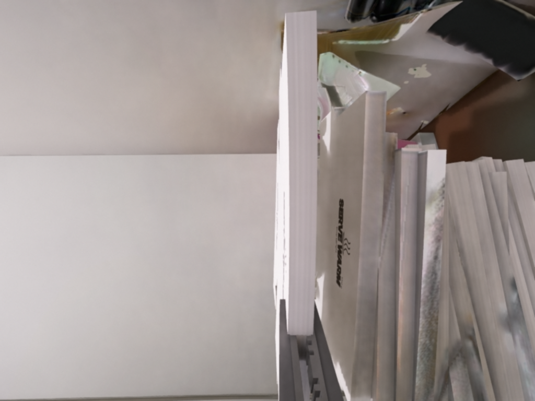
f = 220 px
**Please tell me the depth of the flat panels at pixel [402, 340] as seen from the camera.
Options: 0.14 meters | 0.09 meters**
0.14 meters

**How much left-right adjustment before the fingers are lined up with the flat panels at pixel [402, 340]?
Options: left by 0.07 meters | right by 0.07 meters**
right by 0.07 meters

